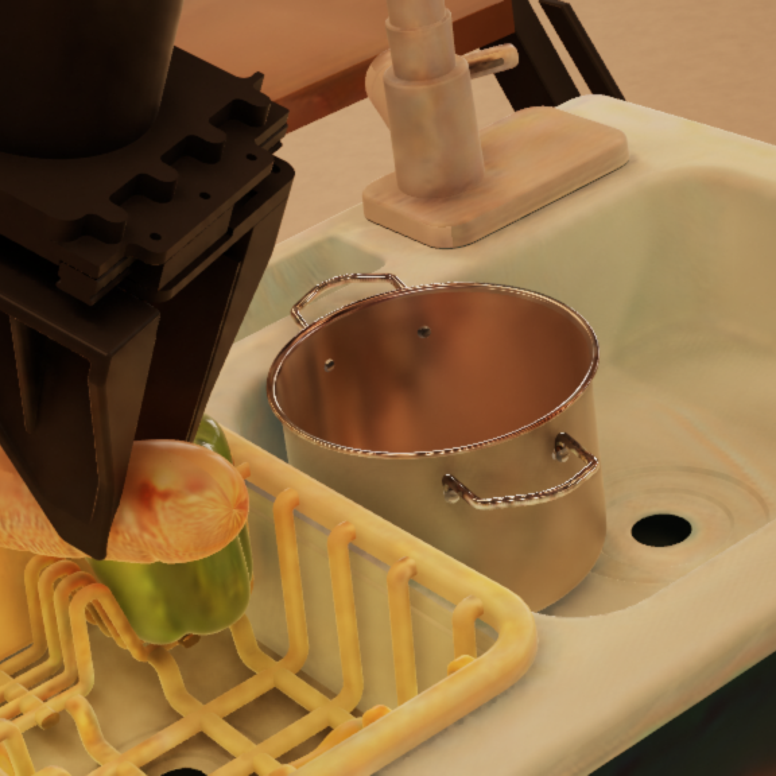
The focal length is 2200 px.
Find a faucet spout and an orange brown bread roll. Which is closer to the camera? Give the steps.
Faucet spout: at (398, 77), depth ≈ 72.0 cm
Orange brown bread roll: at (160, 511), depth ≈ 49.2 cm
Compare the depths: 49.2 < 72.0
Closer: orange brown bread roll
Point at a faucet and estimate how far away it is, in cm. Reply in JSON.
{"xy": [519, 174], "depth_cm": 73.4}
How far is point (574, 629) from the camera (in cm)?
53.4
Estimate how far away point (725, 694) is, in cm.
55.8
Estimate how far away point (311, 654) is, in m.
0.617
